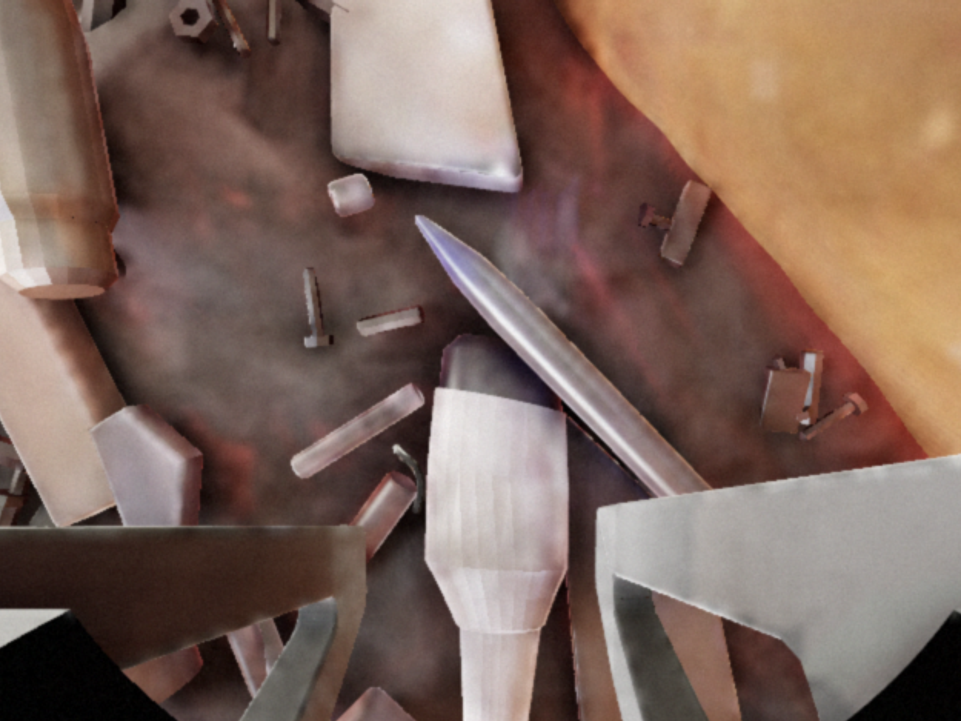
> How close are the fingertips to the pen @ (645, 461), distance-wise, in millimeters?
36 mm
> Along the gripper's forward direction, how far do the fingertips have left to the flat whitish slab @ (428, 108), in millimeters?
27 mm
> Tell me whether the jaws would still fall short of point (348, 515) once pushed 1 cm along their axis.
yes
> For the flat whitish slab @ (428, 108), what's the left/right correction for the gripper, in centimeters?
1.3 cm to the left
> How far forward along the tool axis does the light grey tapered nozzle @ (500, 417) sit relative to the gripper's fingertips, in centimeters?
1.0 cm
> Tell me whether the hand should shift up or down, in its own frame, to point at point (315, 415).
up
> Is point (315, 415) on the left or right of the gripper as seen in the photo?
left
